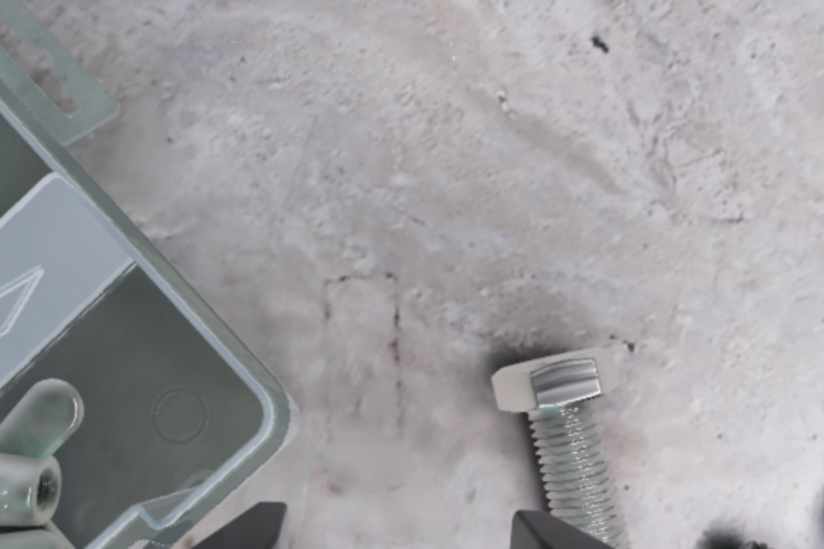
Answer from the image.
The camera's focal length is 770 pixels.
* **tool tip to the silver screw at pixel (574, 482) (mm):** 75
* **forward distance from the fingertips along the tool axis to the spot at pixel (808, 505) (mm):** 67
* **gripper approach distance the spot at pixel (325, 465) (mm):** 81
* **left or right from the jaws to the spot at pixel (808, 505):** right
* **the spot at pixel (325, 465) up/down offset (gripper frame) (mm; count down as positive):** 24
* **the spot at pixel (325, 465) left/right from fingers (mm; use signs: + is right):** -12
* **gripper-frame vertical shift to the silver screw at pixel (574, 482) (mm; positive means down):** 17
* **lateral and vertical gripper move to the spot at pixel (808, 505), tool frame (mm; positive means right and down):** 98, 26
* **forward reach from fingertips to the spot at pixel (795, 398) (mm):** 76
